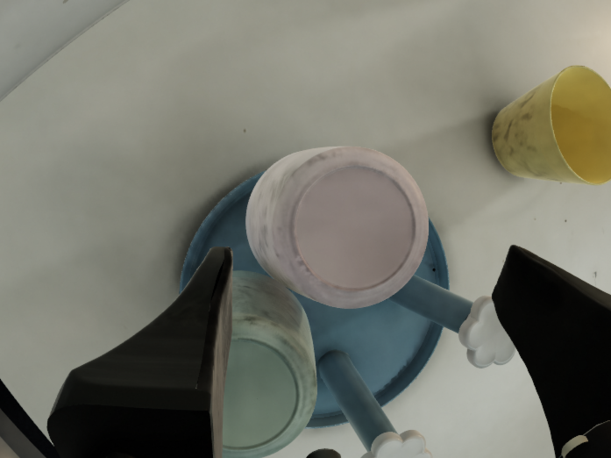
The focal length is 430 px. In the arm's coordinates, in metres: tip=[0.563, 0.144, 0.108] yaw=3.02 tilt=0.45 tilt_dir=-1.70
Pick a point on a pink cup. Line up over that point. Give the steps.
Pink cup: pixel (330, 236)
Going straight down, the gripper lands at: (361, 264)
Error right in the picture ≈ -0.011 m
Error up in the picture ≈ 0.010 m
Picture right, in the arm's axes = (cos(yaw), sin(yaw)) = (cos(3.02), sin(3.02)) = (-0.993, 0.121)
Picture up, in the arm's axes = (-sin(yaw), cos(yaw)) = (-0.121, -0.993)
Move = error right * picture right + error up * picture up = -0.011 * (-0.993, 0.121) + 0.010 * (-0.121, -0.993) = (0.010, -0.011) m
Target = tip + move = (0.563, 0.144) + (0.010, -0.011) = (0.573, 0.133) m
Length of the move = sqrt(0.010^2 + (-0.011)^2) = 0.015 m
Lined up before the move (within 0.02 m)? 0.015 < 0.02, so yes
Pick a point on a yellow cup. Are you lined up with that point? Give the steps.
Yellow cup: pixel (530, 128)
Going straight down, the gripper lands at: (361, 264)
Error right in the picture ≈ 0.137 m
Error up in the picture ≈ 0.071 m
Picture right, in the arm's axes = (cos(yaw), sin(yaw)) = (cos(3.02), sin(3.02)) = (-0.993, 0.121)
Picture up, in the arm's axes = (-sin(yaw), cos(yaw)) = (-0.121, -0.993)
Move = error right * picture right + error up * picture up = 0.137 * (-0.993, 0.121) + 0.071 * (-0.121, -0.993) = (-0.145, -0.054) m
Target = tip + move = (0.563, 0.144) + (-0.145, -0.054) = (0.418, 0.090) m
Length of the move = sqrt((-0.145)^2 + (-0.054)^2) = 0.155 m
Lined up (within 0.02 m)? 0.155 >= 0.02, so no
